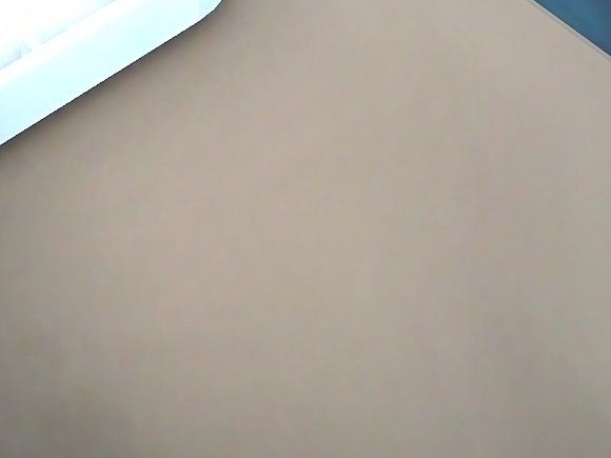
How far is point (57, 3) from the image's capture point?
0.161 m

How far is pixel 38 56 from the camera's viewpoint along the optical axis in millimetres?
146

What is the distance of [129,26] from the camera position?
15.3 centimetres

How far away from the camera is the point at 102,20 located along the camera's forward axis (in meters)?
0.149

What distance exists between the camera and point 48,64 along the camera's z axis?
14.8cm

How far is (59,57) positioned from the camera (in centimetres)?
14.8

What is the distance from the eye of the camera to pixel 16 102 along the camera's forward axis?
15.0cm

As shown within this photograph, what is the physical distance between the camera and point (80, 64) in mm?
153
